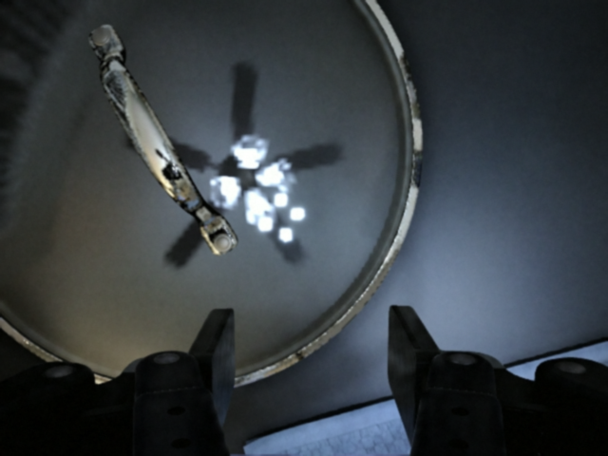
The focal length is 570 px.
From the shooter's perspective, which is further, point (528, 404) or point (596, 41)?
point (596, 41)

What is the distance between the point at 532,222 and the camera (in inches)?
11.96

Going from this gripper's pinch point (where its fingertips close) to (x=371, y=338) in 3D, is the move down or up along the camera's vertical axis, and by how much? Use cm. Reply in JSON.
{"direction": "down", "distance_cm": 2.8}

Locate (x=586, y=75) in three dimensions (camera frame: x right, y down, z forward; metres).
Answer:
(0.151, -0.082, 0.303)

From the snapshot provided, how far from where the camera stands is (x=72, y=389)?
0.098 metres

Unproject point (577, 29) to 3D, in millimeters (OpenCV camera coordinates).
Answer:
(146, -106, 303)

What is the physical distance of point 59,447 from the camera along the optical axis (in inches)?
3.88

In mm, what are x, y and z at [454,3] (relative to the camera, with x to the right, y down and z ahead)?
(80, -119, 301)

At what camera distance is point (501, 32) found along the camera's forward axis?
0.990 ft

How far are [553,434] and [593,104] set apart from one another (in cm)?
25.4

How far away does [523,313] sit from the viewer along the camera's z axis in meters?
0.304

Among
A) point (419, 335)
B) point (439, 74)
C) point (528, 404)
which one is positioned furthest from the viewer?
point (439, 74)

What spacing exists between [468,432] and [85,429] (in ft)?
0.215

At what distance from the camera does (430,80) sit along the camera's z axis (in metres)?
0.301

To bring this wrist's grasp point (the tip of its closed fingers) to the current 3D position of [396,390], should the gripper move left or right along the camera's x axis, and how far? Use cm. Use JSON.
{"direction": "right", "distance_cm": 2.1}

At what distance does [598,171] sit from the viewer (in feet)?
0.998

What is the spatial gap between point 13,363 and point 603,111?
341 millimetres

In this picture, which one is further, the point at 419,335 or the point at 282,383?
the point at 282,383

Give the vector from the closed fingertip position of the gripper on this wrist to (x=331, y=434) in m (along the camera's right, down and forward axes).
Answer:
(0.012, 0.077, 0.140)

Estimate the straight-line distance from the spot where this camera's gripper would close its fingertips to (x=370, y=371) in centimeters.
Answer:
15.6

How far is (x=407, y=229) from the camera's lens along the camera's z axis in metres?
0.290

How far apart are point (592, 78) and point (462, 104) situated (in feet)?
0.235

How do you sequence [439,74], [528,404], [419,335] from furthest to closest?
[439,74]
[419,335]
[528,404]

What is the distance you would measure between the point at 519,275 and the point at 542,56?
4.63 inches

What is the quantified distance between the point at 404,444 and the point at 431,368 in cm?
21.3

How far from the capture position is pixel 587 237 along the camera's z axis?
0.999 ft

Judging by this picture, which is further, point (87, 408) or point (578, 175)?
point (578, 175)
